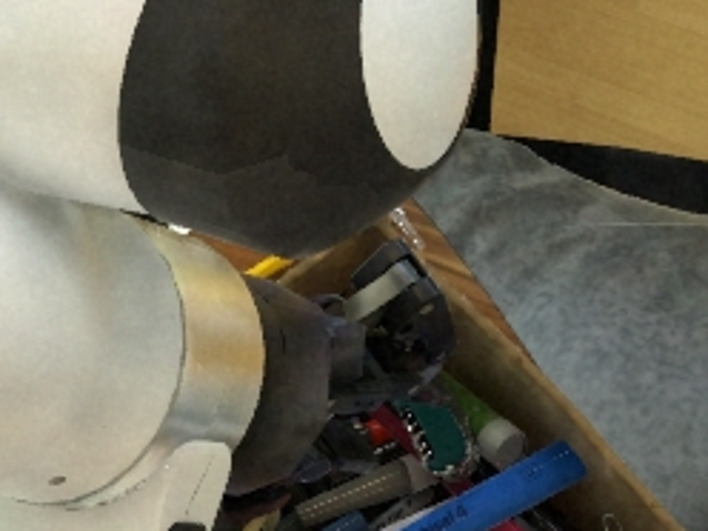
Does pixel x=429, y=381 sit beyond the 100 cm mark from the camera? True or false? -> False
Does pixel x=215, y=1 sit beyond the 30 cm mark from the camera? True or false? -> True
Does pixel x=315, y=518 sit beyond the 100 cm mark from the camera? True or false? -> False
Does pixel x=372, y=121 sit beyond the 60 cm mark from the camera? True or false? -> False
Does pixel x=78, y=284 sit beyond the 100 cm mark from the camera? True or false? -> False
